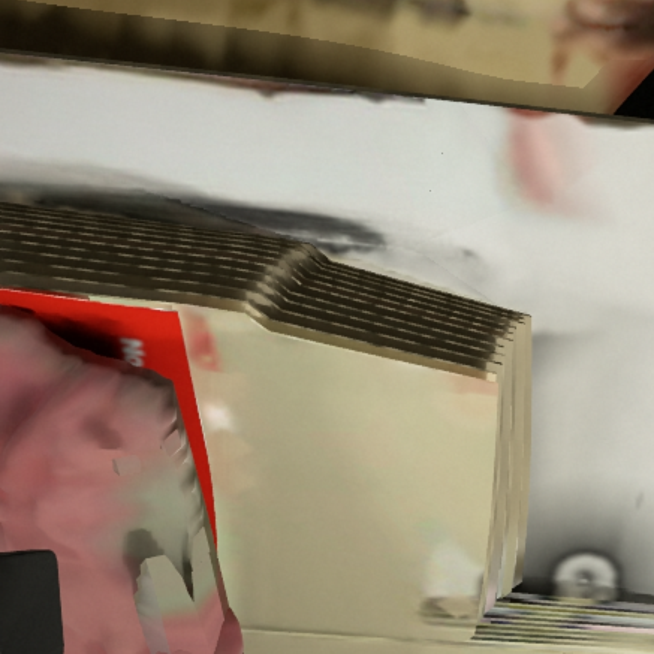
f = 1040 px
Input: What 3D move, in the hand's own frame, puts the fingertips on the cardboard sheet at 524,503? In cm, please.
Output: 1.7 cm right, 3.6 cm down, 12.2 cm forward
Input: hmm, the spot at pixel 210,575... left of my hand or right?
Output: left
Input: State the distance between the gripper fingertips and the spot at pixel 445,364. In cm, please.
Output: approx. 8.3 cm
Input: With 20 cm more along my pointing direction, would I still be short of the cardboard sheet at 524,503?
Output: no
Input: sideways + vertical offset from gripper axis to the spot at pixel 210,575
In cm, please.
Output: 4.5 cm left, 2.8 cm down
